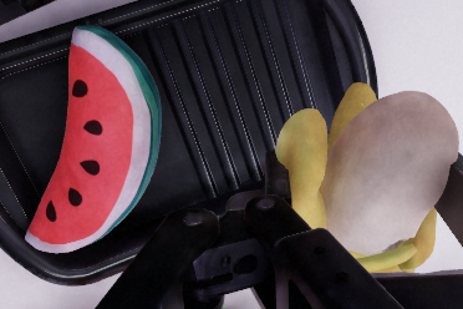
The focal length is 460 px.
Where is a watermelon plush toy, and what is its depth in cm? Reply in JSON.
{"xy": [116, 102], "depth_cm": 24.5}
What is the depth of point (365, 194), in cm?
15.0
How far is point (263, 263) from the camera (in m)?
0.12
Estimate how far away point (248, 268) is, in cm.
11.0
